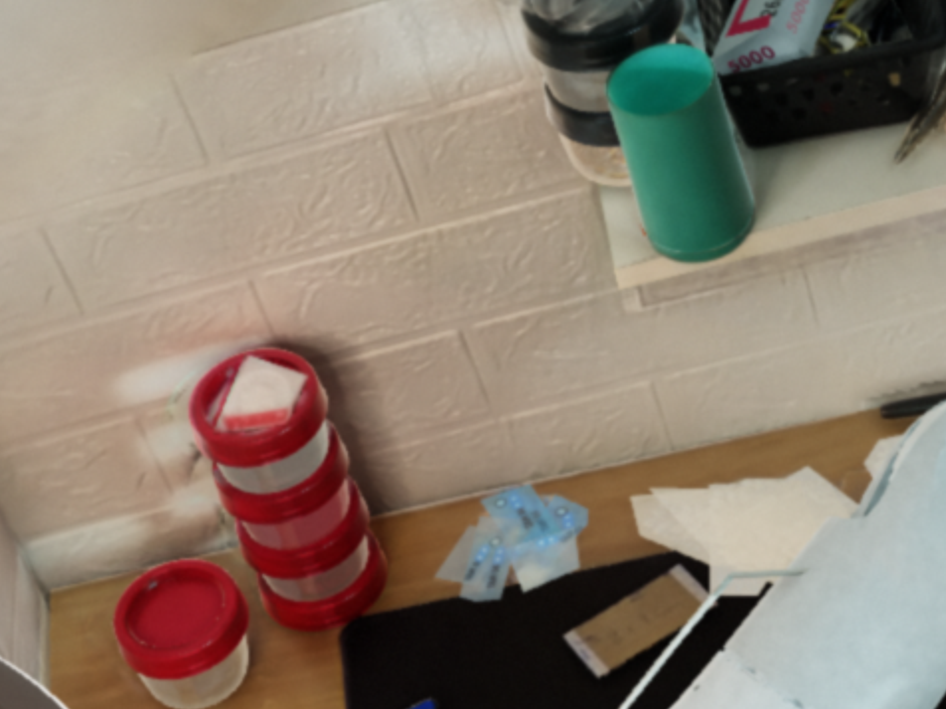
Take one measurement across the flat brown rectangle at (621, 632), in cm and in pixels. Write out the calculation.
Real span ~ 8.3 cm
Edge pixels: (578, 659), (699, 584)
Span in the image = sqrt((699 - 578)**2 + (659 - 584)**2) = 142 px
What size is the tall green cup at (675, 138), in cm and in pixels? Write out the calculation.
Real span ~ 10.1 cm
Edge pixels: (649, 46), (708, 250)
Span in the image = sqrt((708 - 649)**2 + (250 - 46)**2) = 212 px
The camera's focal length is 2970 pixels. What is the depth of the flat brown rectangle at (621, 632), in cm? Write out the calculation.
Distance = focal length * real span / span in the image = 2970 * 8.3 / 142 = 173.6 cm
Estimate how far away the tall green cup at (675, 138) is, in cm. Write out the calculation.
Distance = focal length * real span / span in the image = 2970 * 10.1 / 212 = 141.5 cm
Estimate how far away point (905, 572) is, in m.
1.15
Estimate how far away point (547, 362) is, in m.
1.73
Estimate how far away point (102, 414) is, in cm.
172.7
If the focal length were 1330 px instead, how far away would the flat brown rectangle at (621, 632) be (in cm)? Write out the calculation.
Distance = focal length * real span / span in the image = 1330 * 8.3 / 142 = 77.7 cm
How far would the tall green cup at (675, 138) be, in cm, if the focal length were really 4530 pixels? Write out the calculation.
Distance = focal length * real span / span in the image = 4530 * 10.1 / 212 = 215.8 cm
